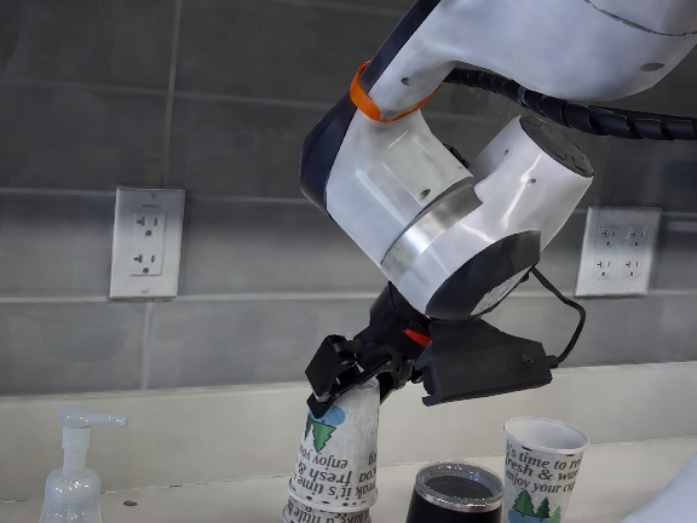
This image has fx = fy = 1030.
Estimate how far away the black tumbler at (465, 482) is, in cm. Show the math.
True size: about 7.8 cm
Endpoints: (417, 472), (503, 491)
Size in the image = sqrt((503 - 417)^2 + (491 - 472)^2) = 88 px
Depth = focal length * true size / size in the image = 1030 * 7.8 / 88 = 91.3 cm
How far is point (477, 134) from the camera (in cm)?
119.1
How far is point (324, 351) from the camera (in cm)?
89.2
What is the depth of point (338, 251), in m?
1.150
